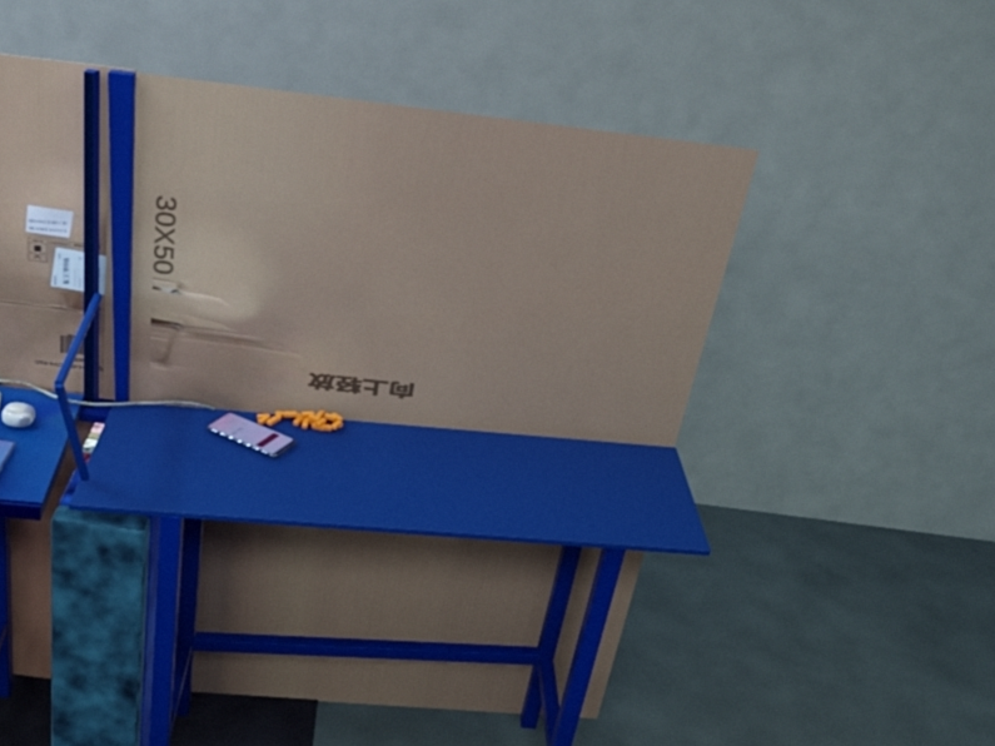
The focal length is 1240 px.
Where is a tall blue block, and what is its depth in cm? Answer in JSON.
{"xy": [93, 712], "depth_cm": 226.7}
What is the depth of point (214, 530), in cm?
255.3
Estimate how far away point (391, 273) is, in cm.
229.4
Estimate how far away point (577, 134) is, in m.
2.184
